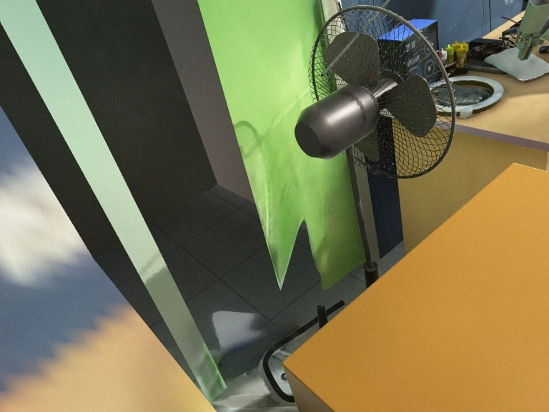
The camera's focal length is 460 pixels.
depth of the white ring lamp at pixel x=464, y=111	4.4 feet
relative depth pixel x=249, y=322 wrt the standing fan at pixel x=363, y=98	3.1 feet
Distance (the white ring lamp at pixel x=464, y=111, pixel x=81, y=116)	3.4 feet
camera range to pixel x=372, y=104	3.2 feet
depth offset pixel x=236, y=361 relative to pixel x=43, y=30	2.7 feet
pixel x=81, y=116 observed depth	3.5 feet
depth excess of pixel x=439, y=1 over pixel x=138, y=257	1.4 feet
